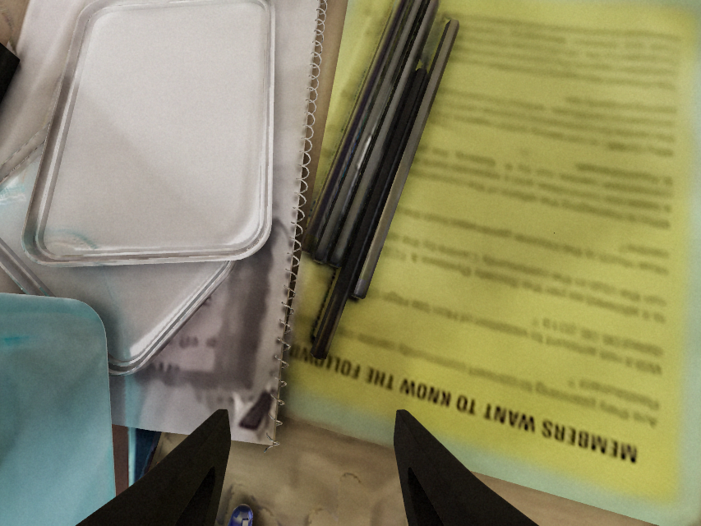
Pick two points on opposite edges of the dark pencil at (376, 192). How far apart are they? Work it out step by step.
True size ~ 16.9 cm
Opposite edges: (317, 358), (422, 68)
Size in pixels = sqrt((422 - 317)**2 + (358 - 68)**2) = 308 px
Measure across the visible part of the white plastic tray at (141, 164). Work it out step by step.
True size ~ 12.8 cm
Opposite edges: (47, 131), (272, 135)
Size in pixels = sqrt((272 - 47)**2 + (135 - 131)**2) = 225 px
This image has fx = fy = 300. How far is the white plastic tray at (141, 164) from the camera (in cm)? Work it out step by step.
Distance from the camera = focal length * true size / size in pixels = 300 * 12.8 / 225 = 17.1 cm
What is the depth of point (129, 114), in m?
0.174
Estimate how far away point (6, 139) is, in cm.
18.7
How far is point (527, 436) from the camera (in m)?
0.135
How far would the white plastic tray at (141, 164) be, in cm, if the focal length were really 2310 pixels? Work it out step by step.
Distance from the camera = focal length * true size / size in pixels = 2310 * 12.8 / 225 = 131.4 cm
